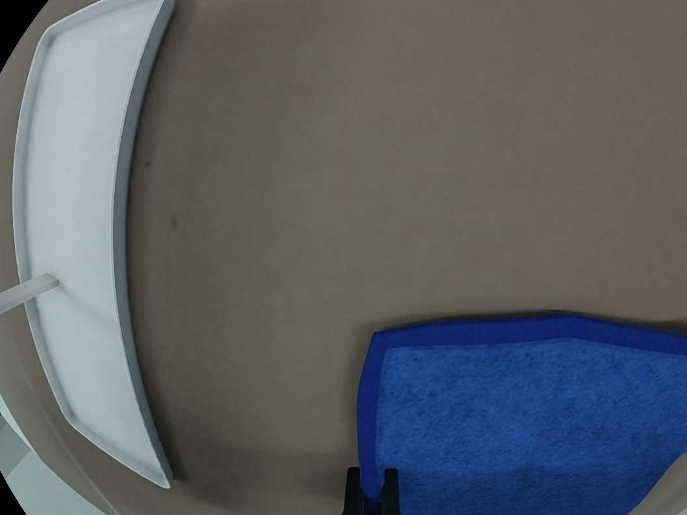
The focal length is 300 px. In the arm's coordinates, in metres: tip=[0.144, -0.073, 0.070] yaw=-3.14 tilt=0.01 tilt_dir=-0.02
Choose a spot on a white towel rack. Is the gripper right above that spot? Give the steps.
White towel rack: at (67, 169)
Going straight down, the gripper lands at: (373, 465)
Error right in the picture: about -0.124 m
Error up in the picture: about 0.129 m
Picture right, in the arm's axes = (cos(yaw), sin(yaw)) = (cos(-3.14), sin(-3.14)) = (-1.000, -0.002)
Picture up, in the arm's axes = (-sin(yaw), cos(yaw)) = (0.002, -1.000)
Move = error right * picture right + error up * picture up = -0.124 * (-1.000, -0.002) + 0.129 * (0.002, -1.000) = (0.124, -0.129) m
New position = tip + move = (0.144, -0.073) + (0.124, -0.129) = (0.268, -0.202) m
Length of the move = sqrt(0.124^2 + (-0.129)^2) = 0.179 m
Lined up (within 0.02 m)? 0.179 >= 0.02, so no
